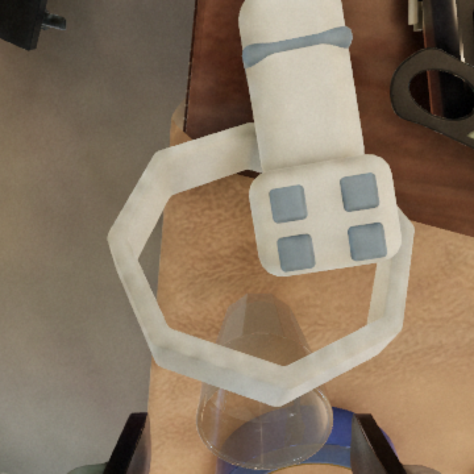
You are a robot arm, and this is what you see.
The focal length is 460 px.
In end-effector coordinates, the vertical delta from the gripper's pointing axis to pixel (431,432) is 0.05 metres down.
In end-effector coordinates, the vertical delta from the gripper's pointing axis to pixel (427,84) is 0.13 metres up.
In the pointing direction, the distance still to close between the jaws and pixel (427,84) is 0.02 metres.
